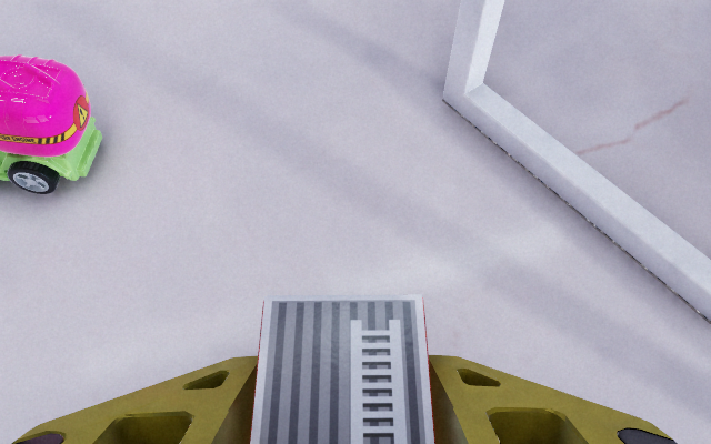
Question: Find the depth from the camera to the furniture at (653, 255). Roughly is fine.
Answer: The camera is 15 centimetres from the furniture at (653, 255).

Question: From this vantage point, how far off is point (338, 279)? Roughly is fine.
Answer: Maybe 16 centimetres.

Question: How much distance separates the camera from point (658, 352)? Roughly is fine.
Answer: I'd estimate 15 centimetres.

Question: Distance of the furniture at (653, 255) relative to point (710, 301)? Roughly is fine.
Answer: Around 2 centimetres, point to point.

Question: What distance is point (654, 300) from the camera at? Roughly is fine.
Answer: That's 16 centimetres.

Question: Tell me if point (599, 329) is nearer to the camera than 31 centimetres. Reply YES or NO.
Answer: YES

